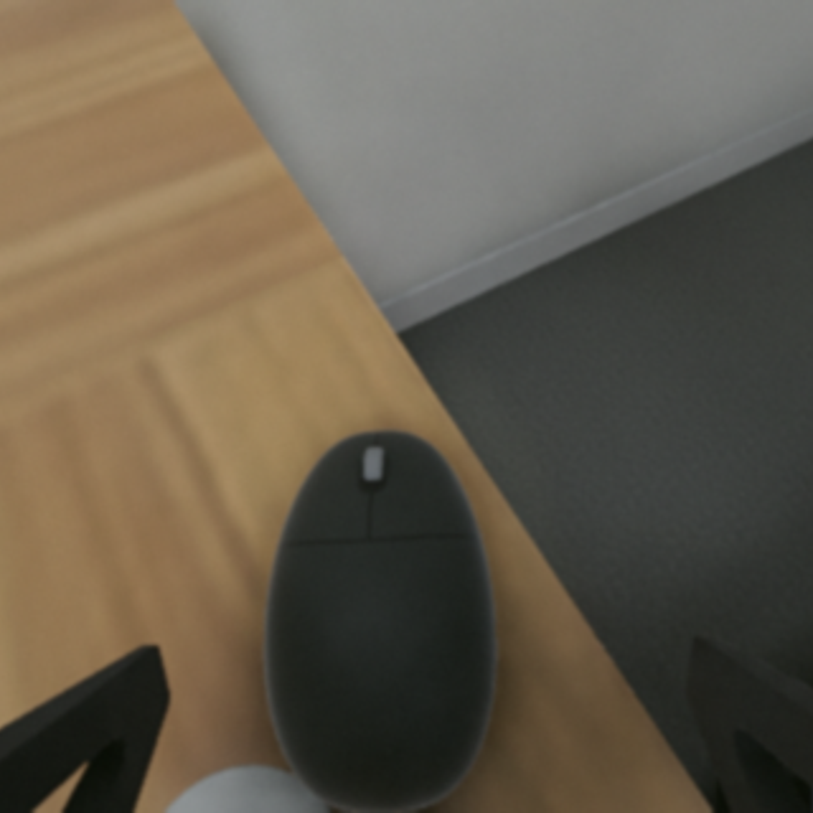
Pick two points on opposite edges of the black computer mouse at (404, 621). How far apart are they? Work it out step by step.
Real size ≈ 6.7 cm
Edge pixels: (264, 621), (494, 621)
Size in the image = 494 - 264 = 230 px
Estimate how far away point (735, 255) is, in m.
1.207
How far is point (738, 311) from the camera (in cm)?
113.4
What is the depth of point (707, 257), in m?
1.208
